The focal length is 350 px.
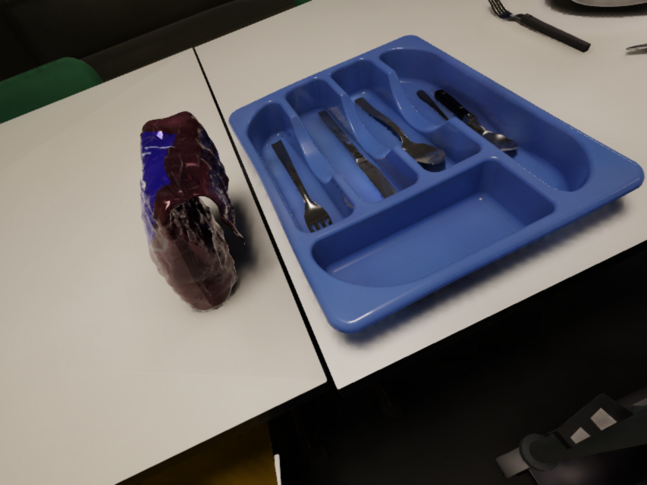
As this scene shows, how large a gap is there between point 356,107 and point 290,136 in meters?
0.11

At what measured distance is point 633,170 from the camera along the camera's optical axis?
285 millimetres

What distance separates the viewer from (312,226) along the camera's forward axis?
1.236 ft

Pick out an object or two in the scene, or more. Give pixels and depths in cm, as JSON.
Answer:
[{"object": "fork", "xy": [573, 39], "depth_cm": 47.0}, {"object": "teaspoon", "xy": [472, 120], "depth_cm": 41.5}, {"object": "blue cutlery tray", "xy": [453, 221], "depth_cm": 34.5}, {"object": "bag", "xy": [207, 280], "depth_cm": 31.2}, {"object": "metal knife", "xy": [365, 166], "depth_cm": 40.8}, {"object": "metal spoon", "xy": [416, 152], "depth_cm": 41.0}]

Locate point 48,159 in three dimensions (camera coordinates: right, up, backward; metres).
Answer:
(-0.460, 0.138, -0.577)

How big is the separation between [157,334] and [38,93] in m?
0.79

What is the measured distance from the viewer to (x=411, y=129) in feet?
1.43

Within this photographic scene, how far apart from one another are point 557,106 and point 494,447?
78.2cm

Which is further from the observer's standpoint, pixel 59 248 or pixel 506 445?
pixel 506 445

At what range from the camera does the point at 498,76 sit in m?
0.47

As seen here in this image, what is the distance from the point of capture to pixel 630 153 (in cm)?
35.6

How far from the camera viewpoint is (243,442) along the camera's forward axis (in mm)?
513

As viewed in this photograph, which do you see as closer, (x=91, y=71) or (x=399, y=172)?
(x=399, y=172)

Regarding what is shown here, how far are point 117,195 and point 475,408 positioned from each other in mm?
923

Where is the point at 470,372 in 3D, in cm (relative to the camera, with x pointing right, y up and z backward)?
(39.2, -34.7, -94.4)

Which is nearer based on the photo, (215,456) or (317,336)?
(317,336)

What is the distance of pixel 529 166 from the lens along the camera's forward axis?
0.37 m

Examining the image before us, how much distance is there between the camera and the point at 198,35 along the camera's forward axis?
1615 mm
